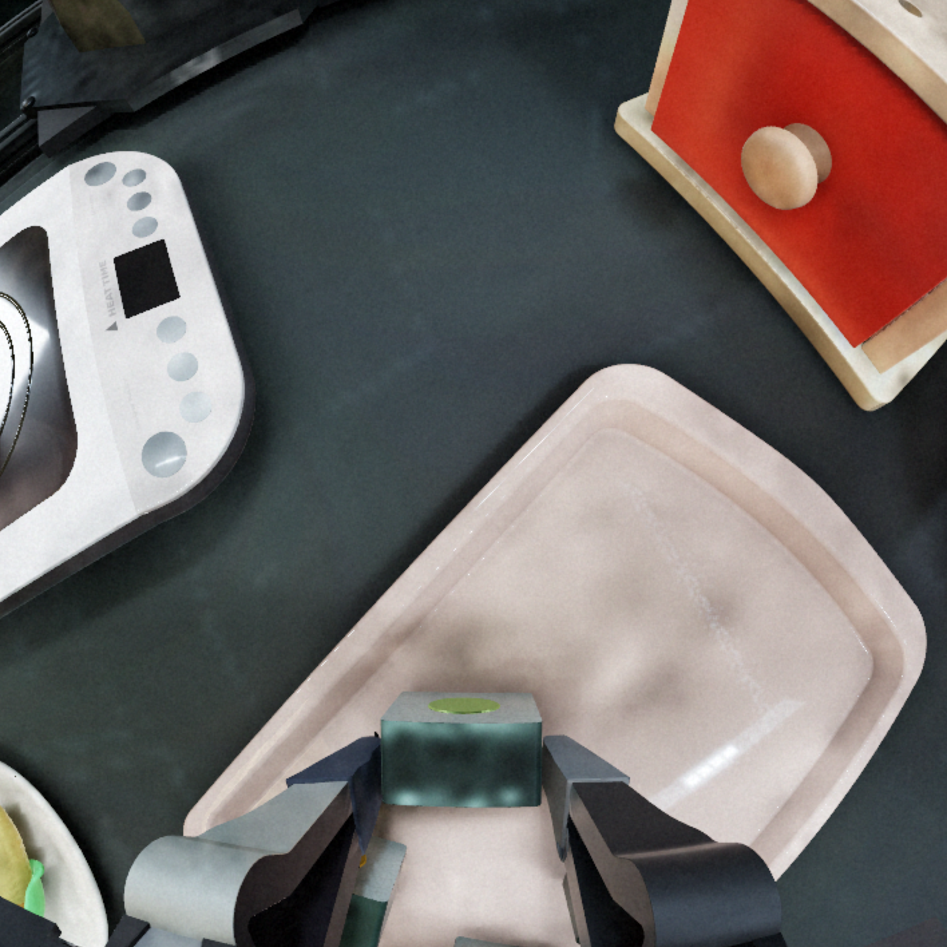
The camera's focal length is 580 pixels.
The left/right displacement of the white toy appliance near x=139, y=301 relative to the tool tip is 10.6 cm left.
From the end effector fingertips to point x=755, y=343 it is 15.7 cm.
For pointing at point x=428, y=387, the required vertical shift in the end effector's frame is up.
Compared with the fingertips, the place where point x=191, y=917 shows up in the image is lower.
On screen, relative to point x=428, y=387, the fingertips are lower.
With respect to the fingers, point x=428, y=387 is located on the left.
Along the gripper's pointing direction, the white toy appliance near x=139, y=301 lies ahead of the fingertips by 4.1 cm.
